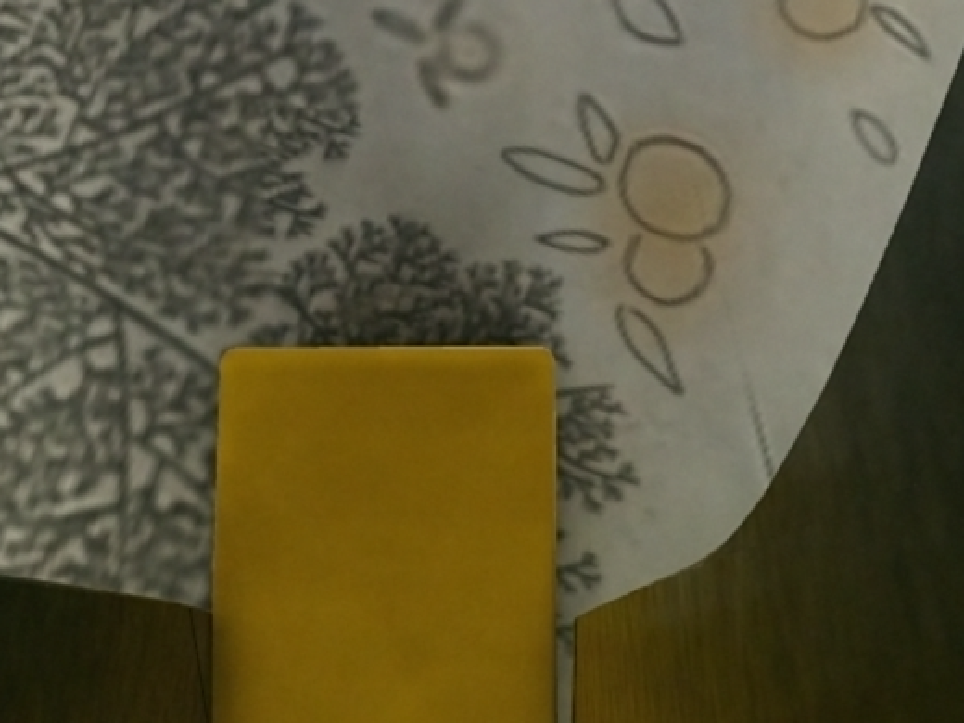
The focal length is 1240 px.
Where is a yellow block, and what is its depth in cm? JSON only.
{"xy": [397, 616], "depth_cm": 8.9}
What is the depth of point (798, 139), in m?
0.122
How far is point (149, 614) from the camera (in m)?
0.076
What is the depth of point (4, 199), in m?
0.121
